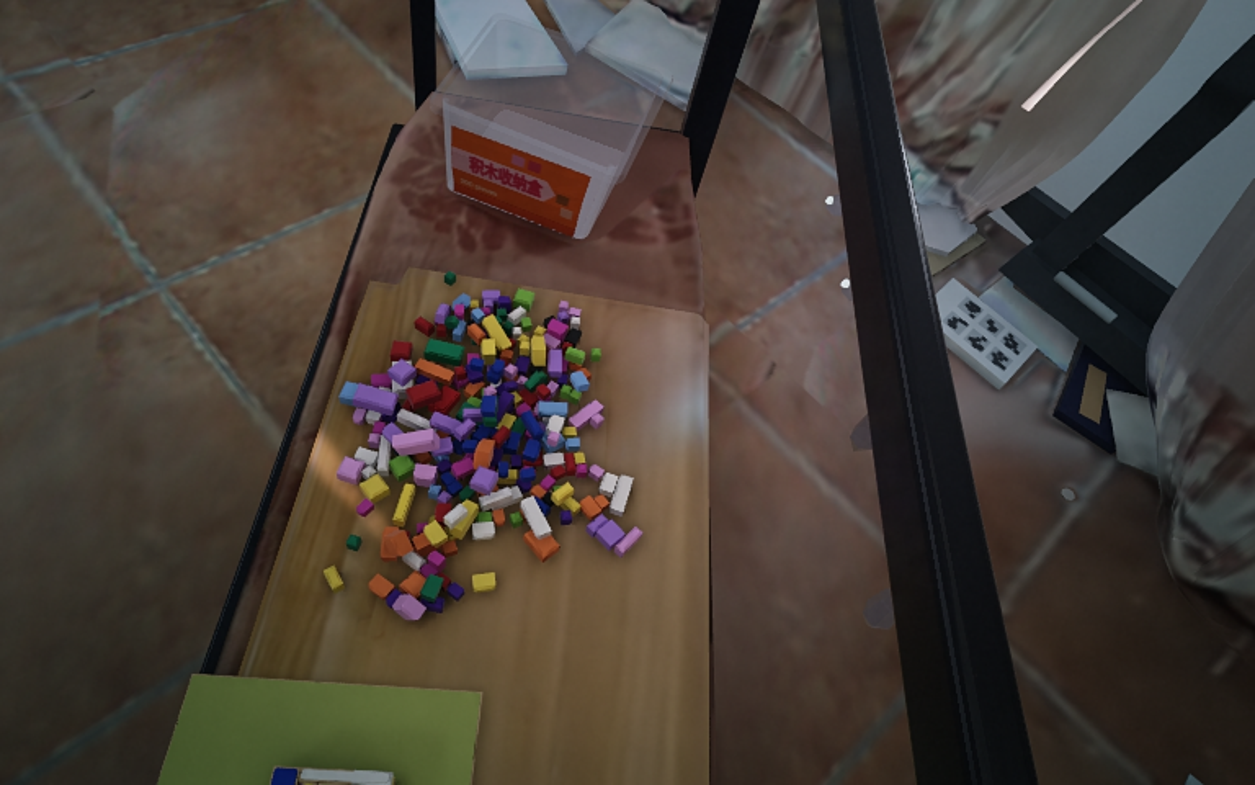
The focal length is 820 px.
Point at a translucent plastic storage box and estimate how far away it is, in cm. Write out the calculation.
Location: (525, 149)
Edge pixels: (439, 84), (634, 158)
Size in pixels = sqrt((634 - 439)^2 + (158 - 84)^2) = 209 px
Real size: about 20.1 cm
Depth = focal length * real size / size in pixels = 820 * 20.1 / 209 = 78.9 cm
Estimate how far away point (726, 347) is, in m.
1.412
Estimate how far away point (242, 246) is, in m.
1.374
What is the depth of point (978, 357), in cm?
146.0
